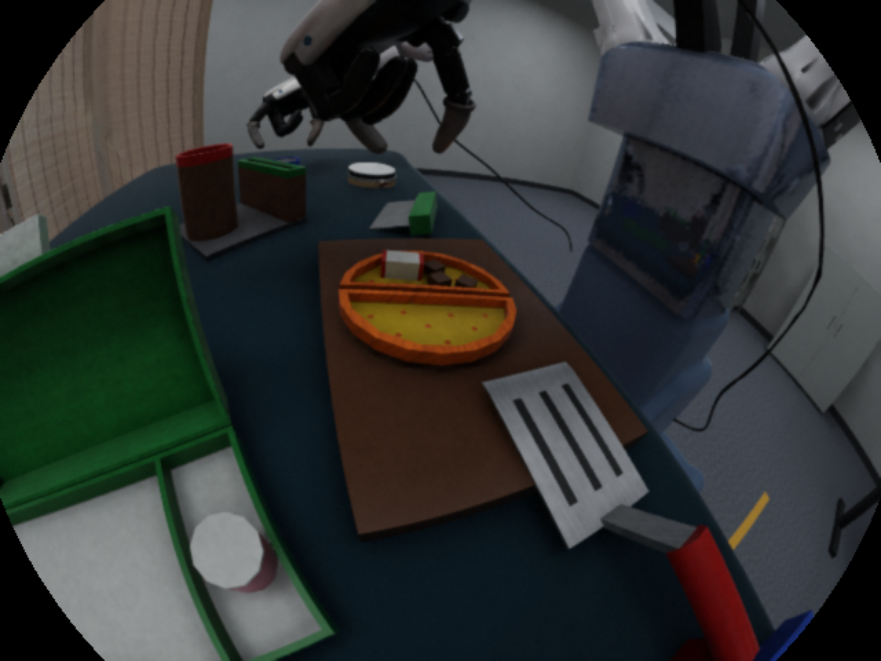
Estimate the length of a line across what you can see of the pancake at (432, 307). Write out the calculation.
Actual size ≈ 10.3 cm
Endpoints: (338, 296), (514, 318)
Apparent size = √((514 - 338)² + (318 - 296)²) = 177 px
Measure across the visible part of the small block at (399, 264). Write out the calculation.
Actual size ≈ 2.8 cm
Endpoints: (381, 263), (423, 267)
Apparent size = √((423 - 381)² + (267 - 263)²) = 42 px
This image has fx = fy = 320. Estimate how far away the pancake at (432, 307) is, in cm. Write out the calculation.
Depth = focal length × actual size / apparent size = 320 × 10.3 / 177 = 18.6 cm
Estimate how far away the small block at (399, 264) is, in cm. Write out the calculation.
Depth = focal length × actual size / apparent size = 320 × 2.8 / 42 = 21.3 cm
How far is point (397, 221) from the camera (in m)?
0.33
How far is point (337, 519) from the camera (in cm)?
10.9
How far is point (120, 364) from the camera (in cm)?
9.7
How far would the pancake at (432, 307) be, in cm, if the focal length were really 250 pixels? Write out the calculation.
Depth = focal length × actual size / apparent size = 250 × 10.3 / 177 = 14.5 cm
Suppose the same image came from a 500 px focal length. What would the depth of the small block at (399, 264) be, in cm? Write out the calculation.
Depth = focal length × actual size / apparent size = 500 × 2.8 / 42 = 33.3 cm
